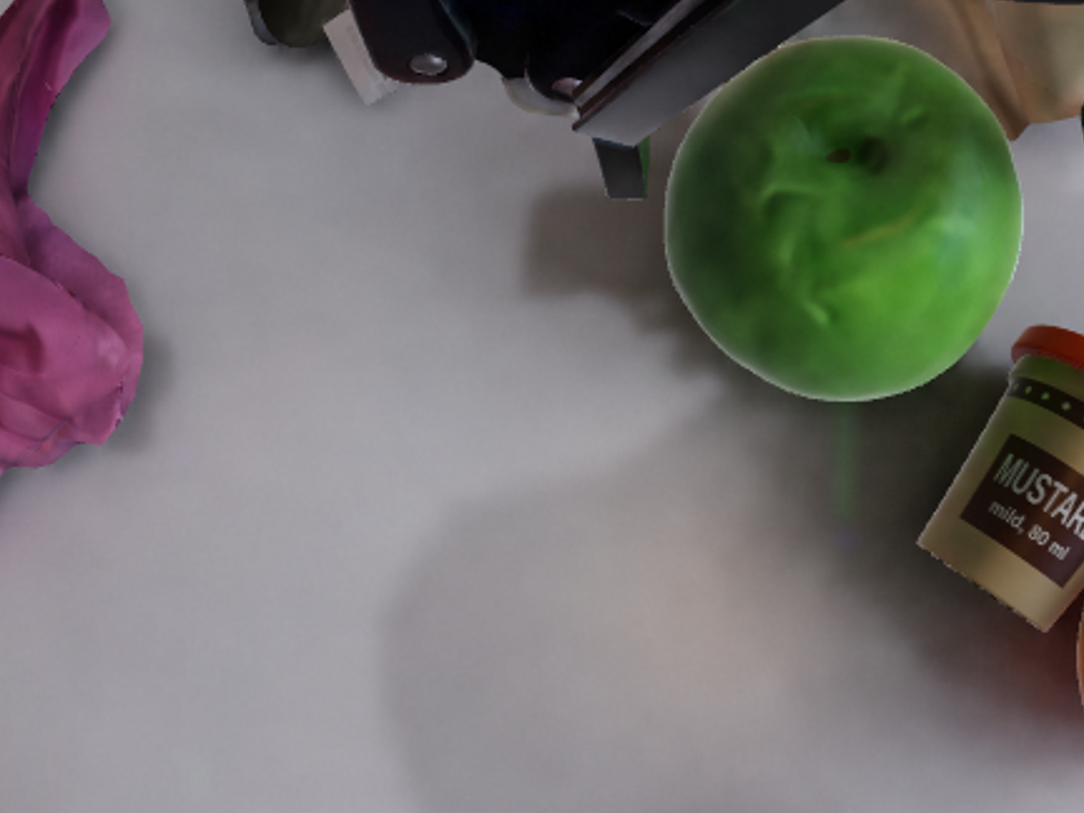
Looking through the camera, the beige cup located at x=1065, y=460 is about 16.5 cm away.
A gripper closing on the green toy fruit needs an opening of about 7.1 cm.
